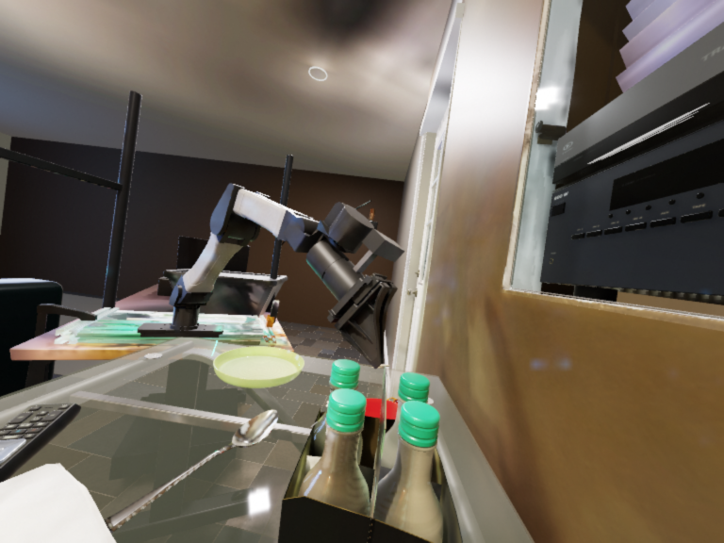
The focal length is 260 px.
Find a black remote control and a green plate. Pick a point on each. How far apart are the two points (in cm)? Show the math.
Black remote control: at (26, 434), depth ≈ 28.8 cm
Green plate: at (239, 365), depth ≈ 58.6 cm
Offset across the image ≈ 9.9 cm
Depth offset = 58.6 − 28.8 = 29.8 cm
Distance = √(offset across the image² + depth offset²) = √(9.9² + 29.8²) = 31.4 cm
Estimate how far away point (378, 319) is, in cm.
38.6
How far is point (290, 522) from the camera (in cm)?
15.8
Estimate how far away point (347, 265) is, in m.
0.414
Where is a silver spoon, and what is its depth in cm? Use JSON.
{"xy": [259, 432], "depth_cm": 37.3}
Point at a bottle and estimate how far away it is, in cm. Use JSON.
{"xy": [419, 427], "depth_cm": 16.4}
